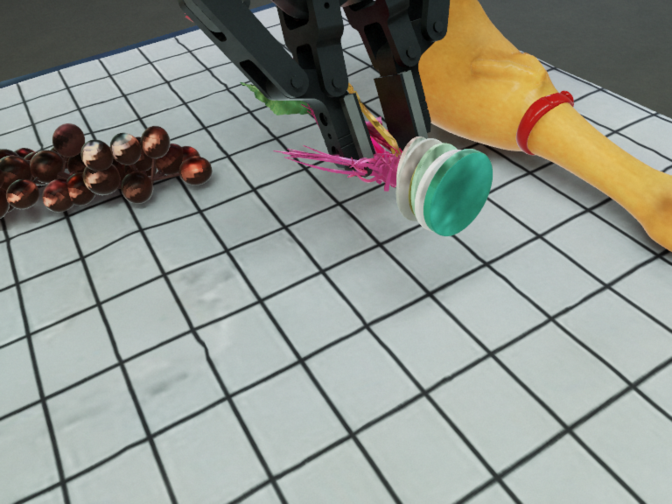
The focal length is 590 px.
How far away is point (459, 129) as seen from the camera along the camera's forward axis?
0.382m

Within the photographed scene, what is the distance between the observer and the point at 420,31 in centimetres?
27.3

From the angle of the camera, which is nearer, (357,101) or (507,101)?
(357,101)

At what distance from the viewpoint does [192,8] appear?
0.756 ft

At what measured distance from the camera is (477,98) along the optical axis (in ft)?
1.182

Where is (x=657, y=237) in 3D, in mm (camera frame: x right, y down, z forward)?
(166, -7, 304)

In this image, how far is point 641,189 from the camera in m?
0.310

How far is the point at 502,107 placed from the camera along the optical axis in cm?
35.2

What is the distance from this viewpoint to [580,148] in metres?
0.330

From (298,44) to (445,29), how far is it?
0.070 m

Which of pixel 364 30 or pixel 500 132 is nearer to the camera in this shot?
pixel 364 30

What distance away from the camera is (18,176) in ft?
1.222

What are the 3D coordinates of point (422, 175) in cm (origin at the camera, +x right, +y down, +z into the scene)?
(3.5, -3.1, 24.1)

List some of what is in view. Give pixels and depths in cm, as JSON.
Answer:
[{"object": "colourful feather shuttlecock", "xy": [428, 196], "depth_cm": 23.4}]

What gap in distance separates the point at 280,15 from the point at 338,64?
0.038 metres

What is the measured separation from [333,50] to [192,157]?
0.558 ft

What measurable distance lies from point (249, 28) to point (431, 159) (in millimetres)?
89

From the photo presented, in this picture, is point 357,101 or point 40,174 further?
point 40,174
